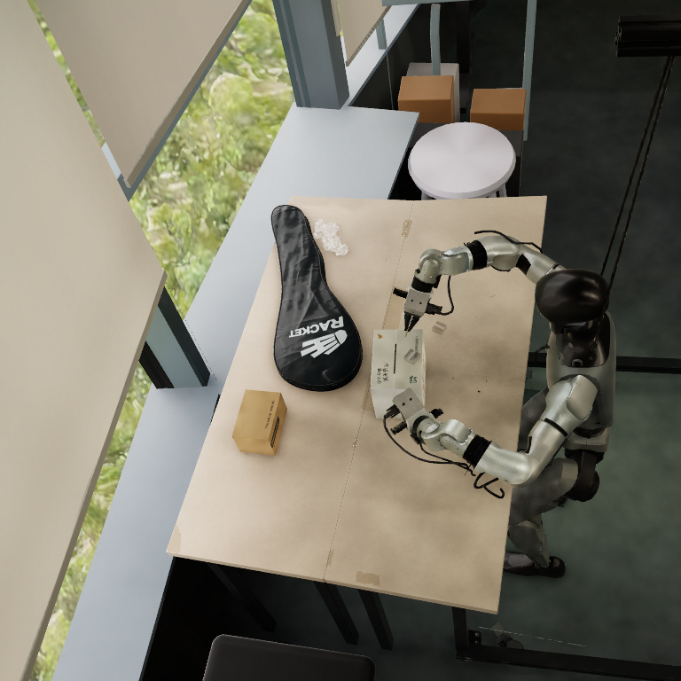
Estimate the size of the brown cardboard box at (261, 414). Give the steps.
Real size: about 15.8 cm
Edges: (252, 453), (267, 391)
Size in pixels = sqrt((267 - 252)^2 + (453 - 391)^2) = 64 px
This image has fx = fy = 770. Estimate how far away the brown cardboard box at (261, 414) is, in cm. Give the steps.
Distance from the camera = focal length * real size / size in pixels = 770 * 15.8 / 64 = 190.1 cm
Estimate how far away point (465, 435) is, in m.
1.588
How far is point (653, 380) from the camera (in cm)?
277.1
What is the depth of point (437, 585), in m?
1.678
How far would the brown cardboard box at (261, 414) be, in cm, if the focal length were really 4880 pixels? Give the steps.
Distance from the camera = focal length * real size / size in pixels = 4880 * 15.8 / 64 = 1204.8 cm
